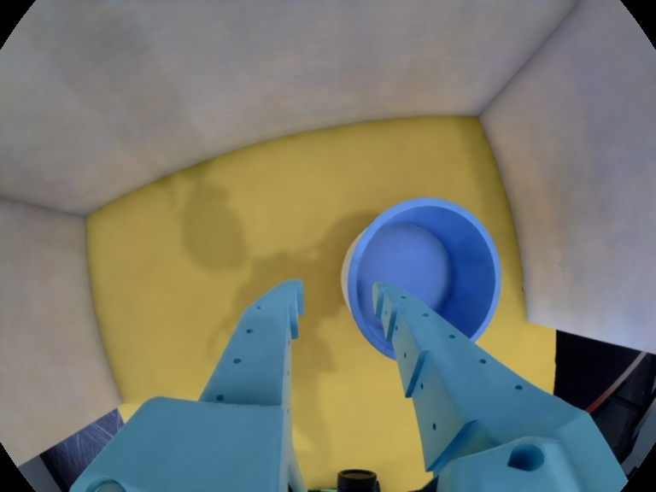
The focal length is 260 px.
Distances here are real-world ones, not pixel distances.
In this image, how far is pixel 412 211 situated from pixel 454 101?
169 mm

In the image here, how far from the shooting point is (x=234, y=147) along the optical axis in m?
0.228

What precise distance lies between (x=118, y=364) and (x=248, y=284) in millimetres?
204

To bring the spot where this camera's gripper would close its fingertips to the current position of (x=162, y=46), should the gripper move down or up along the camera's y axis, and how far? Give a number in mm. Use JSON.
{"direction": "up", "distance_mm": 119}

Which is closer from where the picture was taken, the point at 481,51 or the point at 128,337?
the point at 481,51

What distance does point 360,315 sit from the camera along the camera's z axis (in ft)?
0.374

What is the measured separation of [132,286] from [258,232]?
0.156 m

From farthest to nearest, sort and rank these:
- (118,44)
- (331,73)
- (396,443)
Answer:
(396,443) → (331,73) → (118,44)

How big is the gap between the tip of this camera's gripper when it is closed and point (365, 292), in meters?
0.081

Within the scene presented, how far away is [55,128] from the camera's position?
0.095m

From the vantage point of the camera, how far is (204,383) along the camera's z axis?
21.8cm

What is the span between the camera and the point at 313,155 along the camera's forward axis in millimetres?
235

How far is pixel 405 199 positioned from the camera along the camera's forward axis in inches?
9.16

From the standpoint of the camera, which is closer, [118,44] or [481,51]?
[118,44]

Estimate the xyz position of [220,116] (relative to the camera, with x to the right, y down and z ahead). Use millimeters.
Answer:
(-83, -100, 175)

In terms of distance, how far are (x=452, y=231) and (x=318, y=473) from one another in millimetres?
278

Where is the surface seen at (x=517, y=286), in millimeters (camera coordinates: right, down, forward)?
(201, 43, 227)

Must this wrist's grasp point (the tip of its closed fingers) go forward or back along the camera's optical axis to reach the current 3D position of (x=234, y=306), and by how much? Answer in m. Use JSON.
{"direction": "forward", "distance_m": 0.136}

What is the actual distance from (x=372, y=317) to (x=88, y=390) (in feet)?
1.009

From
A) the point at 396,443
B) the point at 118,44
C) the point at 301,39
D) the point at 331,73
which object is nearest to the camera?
the point at 118,44

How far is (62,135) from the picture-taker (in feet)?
0.345

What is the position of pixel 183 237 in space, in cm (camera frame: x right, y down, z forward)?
(-14.0, -0.8, 22.9)

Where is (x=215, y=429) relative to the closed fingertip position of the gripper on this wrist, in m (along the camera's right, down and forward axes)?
(-0.011, 0.005, -0.067)

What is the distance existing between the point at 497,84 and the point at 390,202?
0.160 meters

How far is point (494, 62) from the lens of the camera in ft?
0.480

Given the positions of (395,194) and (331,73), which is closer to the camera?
(331,73)

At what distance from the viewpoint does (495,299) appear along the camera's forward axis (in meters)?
0.114
